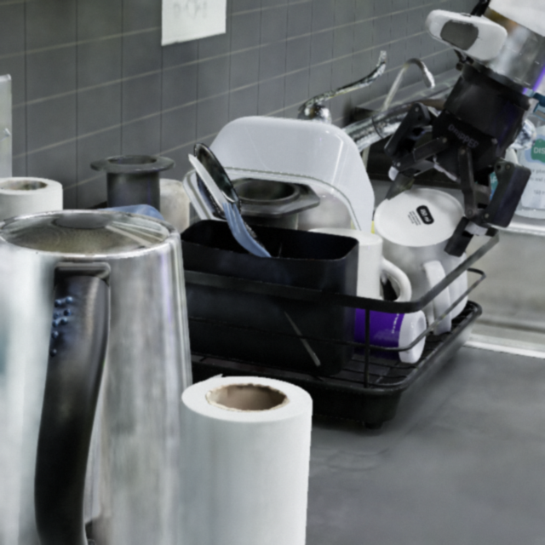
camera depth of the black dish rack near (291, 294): 3.9 ft
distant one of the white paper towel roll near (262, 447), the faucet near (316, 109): the faucet
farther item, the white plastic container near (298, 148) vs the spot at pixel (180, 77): the spot at pixel (180, 77)
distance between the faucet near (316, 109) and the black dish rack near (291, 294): 1.9 ft
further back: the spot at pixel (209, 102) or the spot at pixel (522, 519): the spot at pixel (209, 102)
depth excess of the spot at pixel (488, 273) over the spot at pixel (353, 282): 2.5 ft
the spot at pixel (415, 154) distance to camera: 4.4 ft
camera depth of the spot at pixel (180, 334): 2.9 ft
